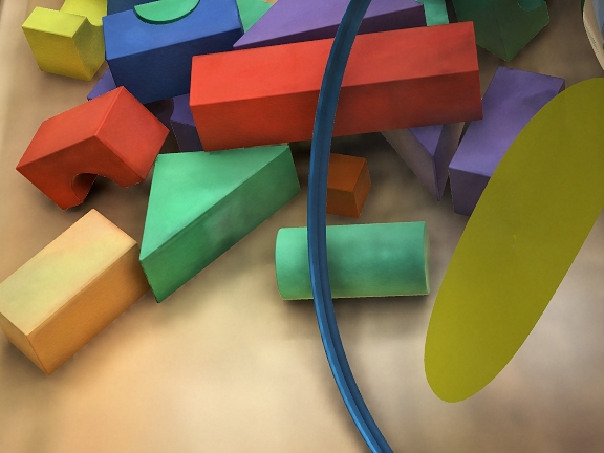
Question: How far are the small red arch block near x=87, y=137 and the spot at pixel x=55, y=36 from each other? In mm, please.
Answer: 131 mm.

Question: How far are the light orange block near x=54, y=305 and the green block near x=196, y=224 from each other? In mm, please.
Answer: 84 mm.

Question: How far are the spot at pixel x=88, y=268 and the spot at pixel x=56, y=273 from each other? In mm, please.
Answer: 17 mm.

Question: How far are the spot at pixel x=104, y=168 and the spot at pixel x=303, y=328 from each other? In mm, please.
Answer: 138 mm.

Question: How far are the spot at pixel x=87, y=417 and the spot at pixel x=28, y=303 from each other? In mm, please.
Answer: 65 mm.

Question: Camera-to-spot at pixel x=56, y=273 range? In mm, please.
Answer: 702 mm.

Question: How far off is the small red arch block near x=87, y=137 from whoever took this picture? In mm, please.
Answer: 716 mm.

Question: At what distance from the camera does the light orange block near x=54, y=305 appear? In mm, please.
Answer: 689 mm.

